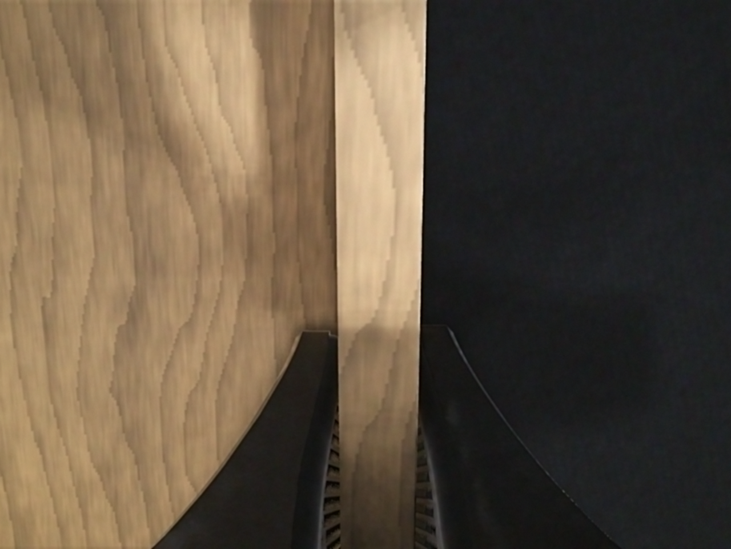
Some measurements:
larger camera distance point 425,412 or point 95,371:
Point 95,371.
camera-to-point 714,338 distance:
4.6 inches.
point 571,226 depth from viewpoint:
4.4 inches.
